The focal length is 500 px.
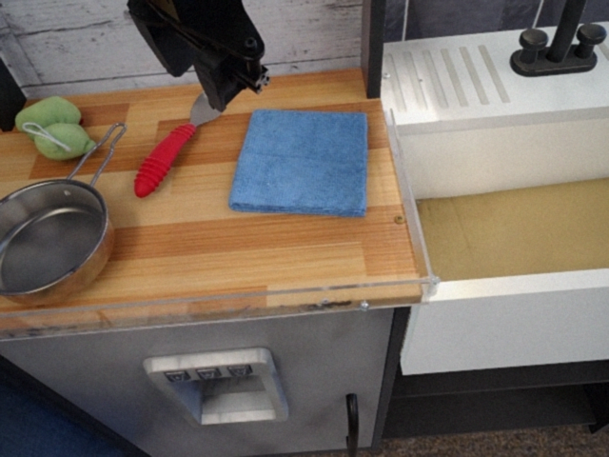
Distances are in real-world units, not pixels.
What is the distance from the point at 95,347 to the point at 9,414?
8.46 inches

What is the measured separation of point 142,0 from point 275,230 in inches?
6.99

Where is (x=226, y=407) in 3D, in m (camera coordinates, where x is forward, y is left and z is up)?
(0.563, 0.088, -0.202)

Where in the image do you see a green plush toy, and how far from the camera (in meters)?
(59,120), 0.420 meters

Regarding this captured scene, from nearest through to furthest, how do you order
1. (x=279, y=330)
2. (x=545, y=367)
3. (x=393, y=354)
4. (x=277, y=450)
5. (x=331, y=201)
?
(x=331, y=201) < (x=279, y=330) < (x=393, y=354) < (x=545, y=367) < (x=277, y=450)

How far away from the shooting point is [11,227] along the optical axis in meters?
0.373

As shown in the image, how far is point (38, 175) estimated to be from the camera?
0.416 m

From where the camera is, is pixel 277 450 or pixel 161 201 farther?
pixel 277 450

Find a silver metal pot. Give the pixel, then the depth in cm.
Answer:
(63, 224), 38.0 cm

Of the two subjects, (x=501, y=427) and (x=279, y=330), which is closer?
(x=279, y=330)

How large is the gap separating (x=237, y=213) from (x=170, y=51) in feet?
0.451

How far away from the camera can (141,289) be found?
343 mm

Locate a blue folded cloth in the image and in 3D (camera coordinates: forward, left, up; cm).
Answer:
[291,178], at (38.5, 1.0, 3.9)

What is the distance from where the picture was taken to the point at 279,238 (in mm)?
361

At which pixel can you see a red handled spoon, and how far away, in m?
(147, 182), 0.386 m

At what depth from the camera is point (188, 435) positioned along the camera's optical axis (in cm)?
63.3

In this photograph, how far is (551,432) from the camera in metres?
0.760

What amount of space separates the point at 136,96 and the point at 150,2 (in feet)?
0.843

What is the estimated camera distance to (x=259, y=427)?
623 mm

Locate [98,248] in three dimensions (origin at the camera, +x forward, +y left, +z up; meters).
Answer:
(0.337, 0.140, -0.014)

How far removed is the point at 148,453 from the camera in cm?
69.8
